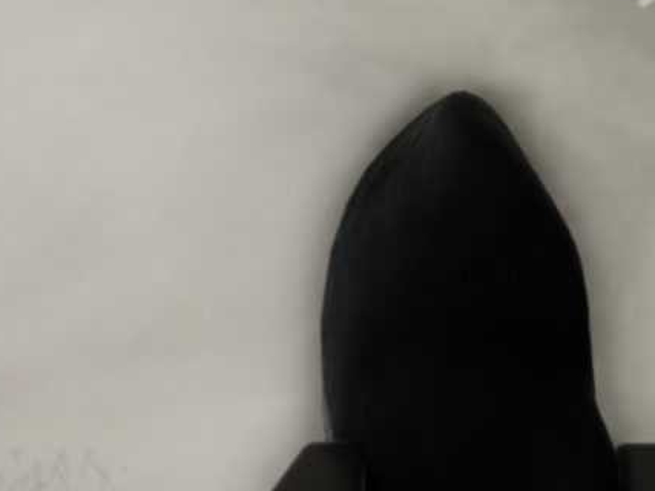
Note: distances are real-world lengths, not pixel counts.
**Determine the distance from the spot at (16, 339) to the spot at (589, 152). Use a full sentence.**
The distance from the spot at (16, 339) to the spot at (589, 152) is 0.044 metres.

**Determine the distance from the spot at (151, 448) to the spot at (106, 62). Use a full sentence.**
The distance from the spot at (151, 448) to the spot at (106, 62) is 0.028 metres.

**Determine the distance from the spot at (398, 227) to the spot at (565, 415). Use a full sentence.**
The distance from the spot at (398, 227) to the spot at (565, 415) is 0.016 metres.

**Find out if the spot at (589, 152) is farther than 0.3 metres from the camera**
no

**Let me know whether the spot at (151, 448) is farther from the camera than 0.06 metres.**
yes

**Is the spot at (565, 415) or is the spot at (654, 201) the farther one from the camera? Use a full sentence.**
Out of the spot at (565, 415) and the spot at (654, 201), the one further from the camera is the spot at (654, 201).

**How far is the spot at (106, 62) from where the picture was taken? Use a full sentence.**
The distance from the camera to the spot at (106, 62) is 0.122 metres.

